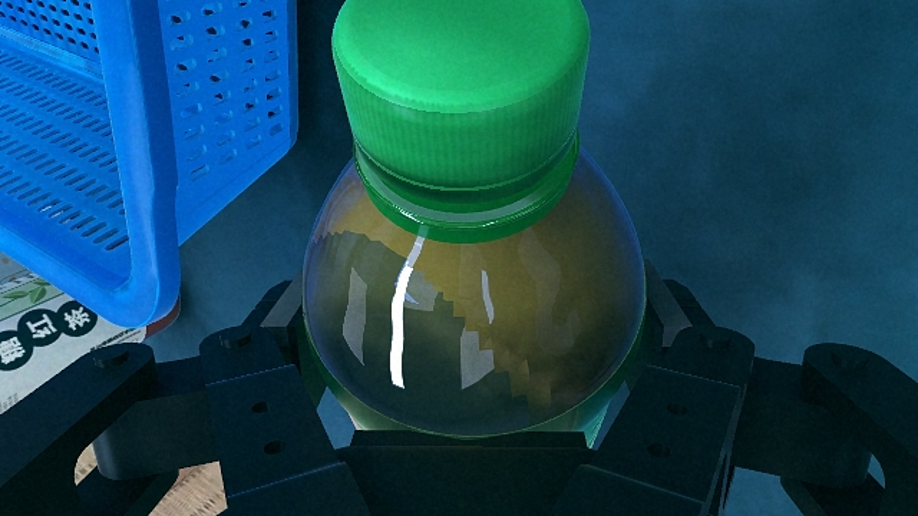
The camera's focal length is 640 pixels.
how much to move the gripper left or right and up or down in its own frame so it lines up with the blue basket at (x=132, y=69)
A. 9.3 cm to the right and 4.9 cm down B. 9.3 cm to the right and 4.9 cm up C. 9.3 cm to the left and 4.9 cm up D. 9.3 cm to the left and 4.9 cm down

C. 9.3 cm to the left and 4.9 cm up

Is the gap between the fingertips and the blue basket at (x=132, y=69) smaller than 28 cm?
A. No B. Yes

B. Yes

